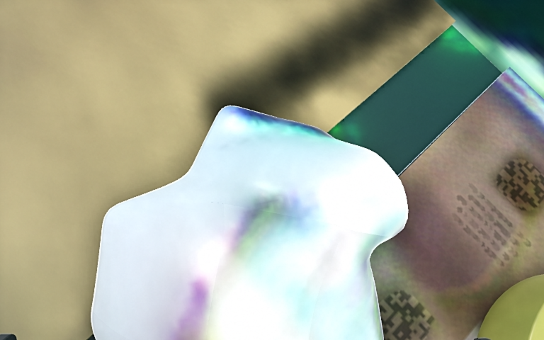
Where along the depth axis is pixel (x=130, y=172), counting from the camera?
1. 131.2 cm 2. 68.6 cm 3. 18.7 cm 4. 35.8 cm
3
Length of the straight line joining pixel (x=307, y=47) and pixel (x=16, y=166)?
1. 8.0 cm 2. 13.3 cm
2
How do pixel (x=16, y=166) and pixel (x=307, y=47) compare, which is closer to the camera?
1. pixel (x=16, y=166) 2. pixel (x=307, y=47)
1
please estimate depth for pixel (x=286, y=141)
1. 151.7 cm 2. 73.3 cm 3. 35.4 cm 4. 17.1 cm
4
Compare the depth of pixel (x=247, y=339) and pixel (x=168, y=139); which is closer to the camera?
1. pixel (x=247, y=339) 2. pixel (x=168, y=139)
1
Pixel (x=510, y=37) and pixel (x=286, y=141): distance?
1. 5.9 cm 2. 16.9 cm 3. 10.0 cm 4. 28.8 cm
2
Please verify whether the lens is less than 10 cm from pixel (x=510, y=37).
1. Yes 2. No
2
